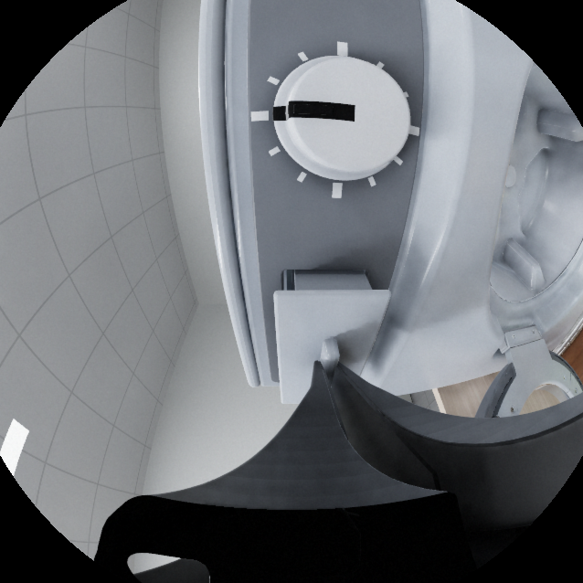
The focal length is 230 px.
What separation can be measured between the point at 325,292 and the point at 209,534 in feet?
0.277

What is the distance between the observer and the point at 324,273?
0.365 ft

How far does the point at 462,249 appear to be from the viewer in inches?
3.31

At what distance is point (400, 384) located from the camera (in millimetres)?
156

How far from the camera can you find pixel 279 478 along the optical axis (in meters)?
0.020

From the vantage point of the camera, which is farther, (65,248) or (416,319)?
(65,248)

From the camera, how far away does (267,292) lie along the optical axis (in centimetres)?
11.7

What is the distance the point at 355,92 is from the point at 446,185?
0.170ft

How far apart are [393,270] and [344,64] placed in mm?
94

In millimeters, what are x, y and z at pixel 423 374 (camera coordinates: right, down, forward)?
(101, 64, 149)

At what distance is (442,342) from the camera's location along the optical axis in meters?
0.125

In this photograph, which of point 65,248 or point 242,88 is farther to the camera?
point 65,248

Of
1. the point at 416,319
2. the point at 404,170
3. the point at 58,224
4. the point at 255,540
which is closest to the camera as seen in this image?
the point at 255,540

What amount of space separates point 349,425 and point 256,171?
0.104 meters

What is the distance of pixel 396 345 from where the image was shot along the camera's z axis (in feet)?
0.418

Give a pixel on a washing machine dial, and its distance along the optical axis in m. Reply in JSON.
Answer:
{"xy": [347, 124], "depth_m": 0.054}

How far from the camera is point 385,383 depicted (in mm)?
152

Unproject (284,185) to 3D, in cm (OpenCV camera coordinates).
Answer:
(-0.3, -4.2, 8.4)
